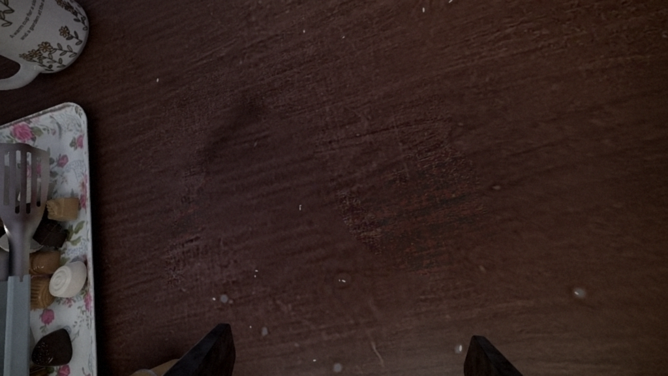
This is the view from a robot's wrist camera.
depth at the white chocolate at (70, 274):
31.2 cm
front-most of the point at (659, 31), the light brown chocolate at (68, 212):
the point at (659, 31)
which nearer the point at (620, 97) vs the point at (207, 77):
the point at (620, 97)
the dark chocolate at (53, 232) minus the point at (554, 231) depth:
8.6 cm
